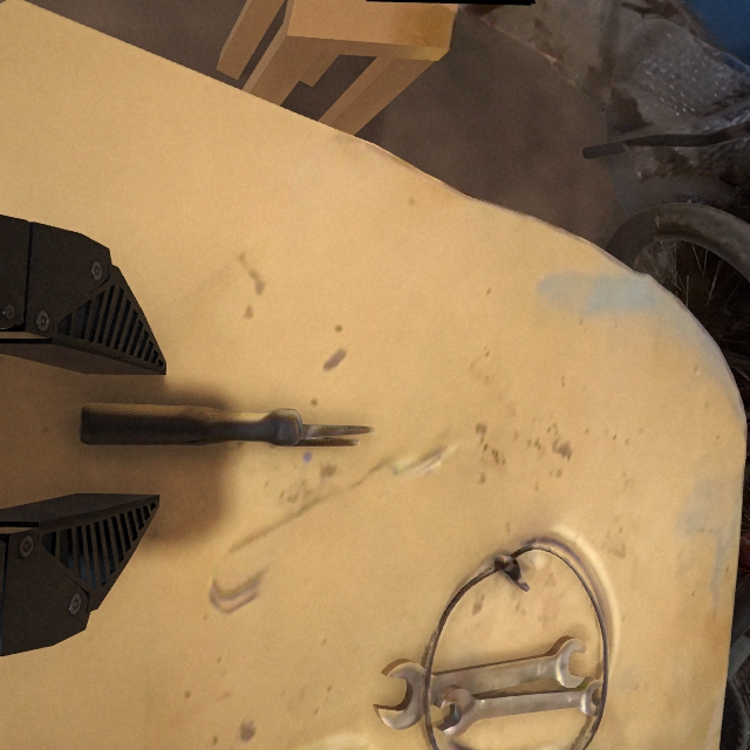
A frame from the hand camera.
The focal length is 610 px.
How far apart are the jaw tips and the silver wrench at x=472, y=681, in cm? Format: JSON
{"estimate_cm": 19.7}
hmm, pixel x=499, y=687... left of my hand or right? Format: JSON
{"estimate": "right"}
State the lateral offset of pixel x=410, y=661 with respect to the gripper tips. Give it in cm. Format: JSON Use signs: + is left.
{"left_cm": -9.5}
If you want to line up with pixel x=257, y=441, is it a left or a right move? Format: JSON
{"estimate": "right"}
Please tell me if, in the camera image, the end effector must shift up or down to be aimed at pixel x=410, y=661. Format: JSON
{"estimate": "down"}
